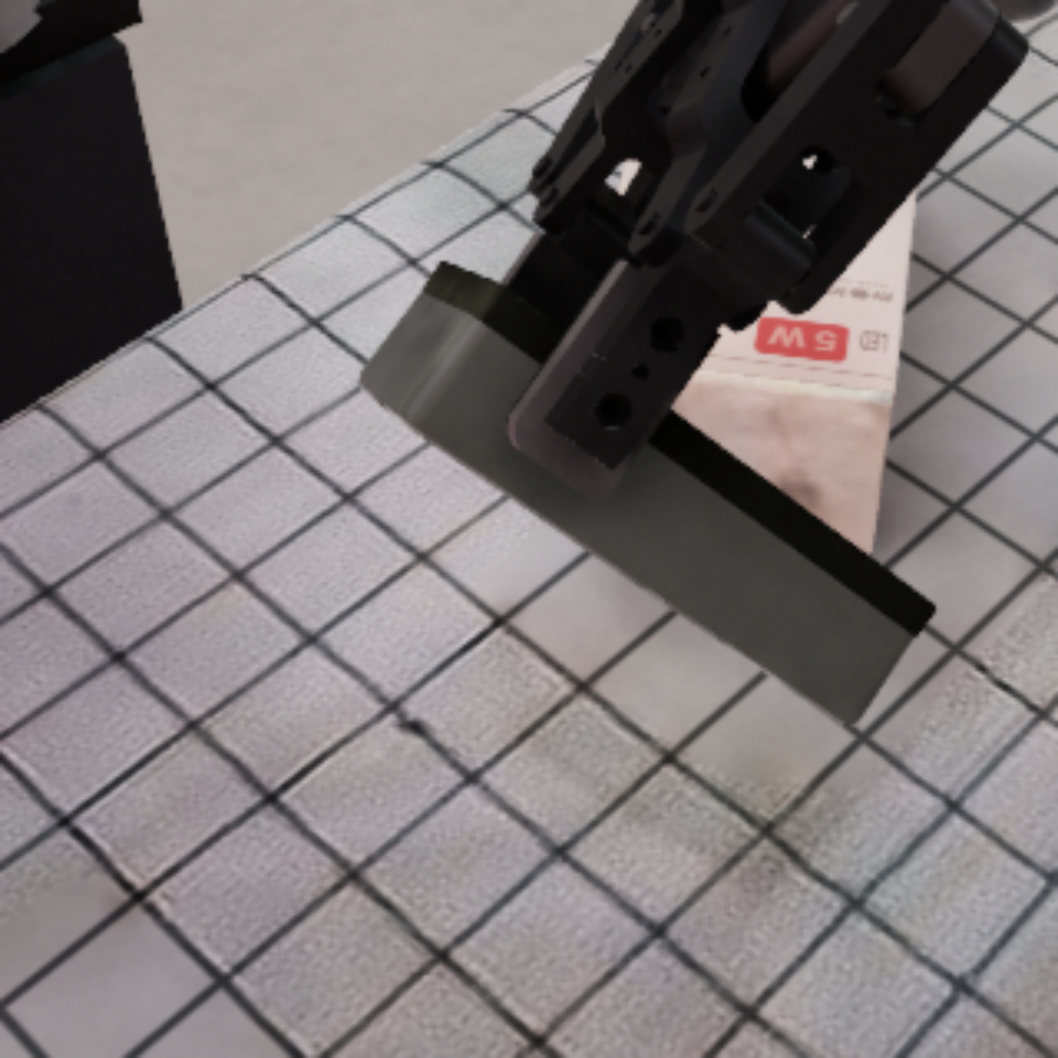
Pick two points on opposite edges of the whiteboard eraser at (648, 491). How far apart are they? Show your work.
Actual size ≈ 2.9 cm
Endpoints: (601, 558), (694, 426)
Size in the image = √((694 - 601)² + (558 - 426)²) = 161 px
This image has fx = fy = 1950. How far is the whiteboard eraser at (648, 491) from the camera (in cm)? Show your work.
Distance = focal length × actual size / size in the image = 1950 × 2.9 / 161 = 35.1 cm
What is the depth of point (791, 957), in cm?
55.4
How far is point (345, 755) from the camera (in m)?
0.59
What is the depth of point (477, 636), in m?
0.63
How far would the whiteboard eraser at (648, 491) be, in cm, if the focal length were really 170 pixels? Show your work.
Distance = focal length × actual size / size in the image = 170 × 2.9 / 161 = 3.1 cm
